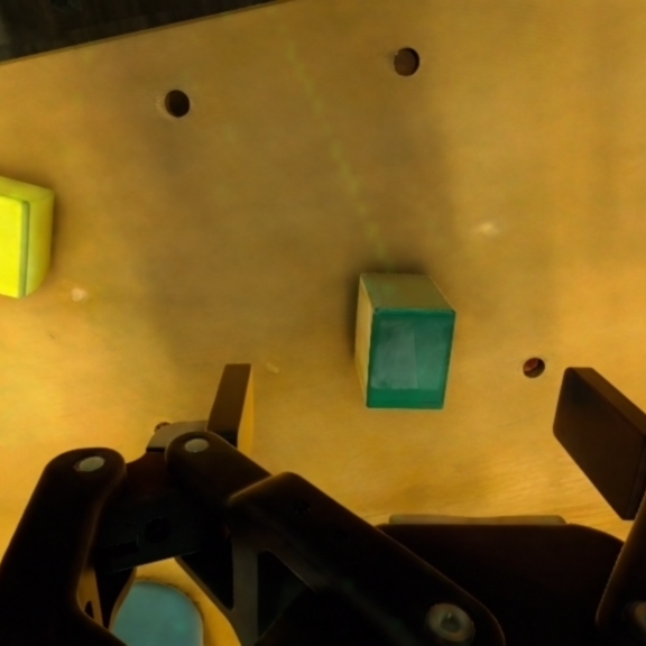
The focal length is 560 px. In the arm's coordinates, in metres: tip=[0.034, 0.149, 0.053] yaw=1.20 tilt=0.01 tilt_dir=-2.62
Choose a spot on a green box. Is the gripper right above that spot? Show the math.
Green box: pixel (412, 308)
Spot straight below the gripper: (387, 348)
Offset right in the image ≈ 0.008 m
Offset up in the image ≈ 0.014 m
Image right, in the arm's axes = (cos(yaw), sin(yaw)) = (cos(1.20), sin(1.20)) = (0.362, 0.932)
Image up, in the arm's axes = (-sin(yaw), cos(yaw)) = (-0.932, 0.362)
Move = offset right * image right + offset up * image up = 0.008 * (0.362, 0.932) + 0.014 * (-0.932, 0.362) = (-0.010, 0.013) m
Goal = tip + move = (0.034, 0.149) + (-0.010, 0.013) = (0.024, 0.162) m
Distance to move = sqrt((-0.010)^2 + 0.013^2) = 0.016 m
Lined up (within 0.02 m)? 0.016 < 0.02, so yes
